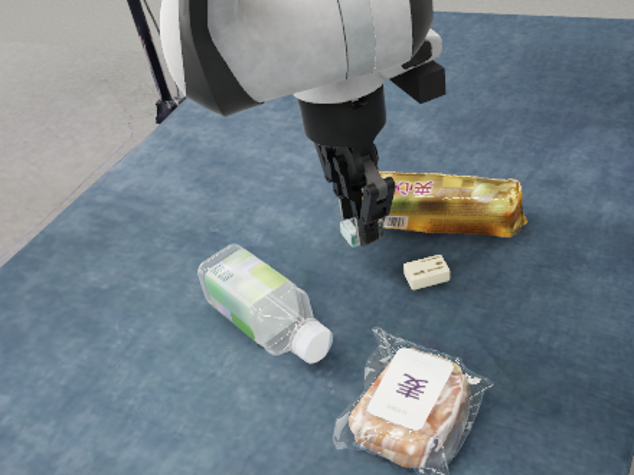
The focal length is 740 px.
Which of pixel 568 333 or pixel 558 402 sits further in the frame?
pixel 568 333

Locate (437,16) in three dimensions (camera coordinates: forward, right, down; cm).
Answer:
(120.5, 19.5, -35.9)

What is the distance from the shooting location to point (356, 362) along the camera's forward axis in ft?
2.238

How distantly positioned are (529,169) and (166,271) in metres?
0.432

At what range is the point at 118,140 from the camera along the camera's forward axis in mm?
2535

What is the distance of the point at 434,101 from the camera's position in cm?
100.8

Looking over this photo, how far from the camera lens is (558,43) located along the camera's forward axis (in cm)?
108.3

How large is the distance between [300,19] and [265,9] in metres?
0.022

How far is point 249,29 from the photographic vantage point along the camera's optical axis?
0.450 meters

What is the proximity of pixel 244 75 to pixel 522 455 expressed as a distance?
36.5 cm

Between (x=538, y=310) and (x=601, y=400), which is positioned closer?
(x=601, y=400)

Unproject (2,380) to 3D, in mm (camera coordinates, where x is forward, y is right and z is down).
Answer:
(720, -309, 141)

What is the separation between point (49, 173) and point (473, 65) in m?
1.759

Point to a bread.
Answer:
(409, 419)

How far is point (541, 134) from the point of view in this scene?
0.917 metres

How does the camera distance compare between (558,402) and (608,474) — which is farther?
(558,402)

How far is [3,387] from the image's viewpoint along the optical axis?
0.713 meters

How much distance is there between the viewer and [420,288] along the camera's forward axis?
743 millimetres
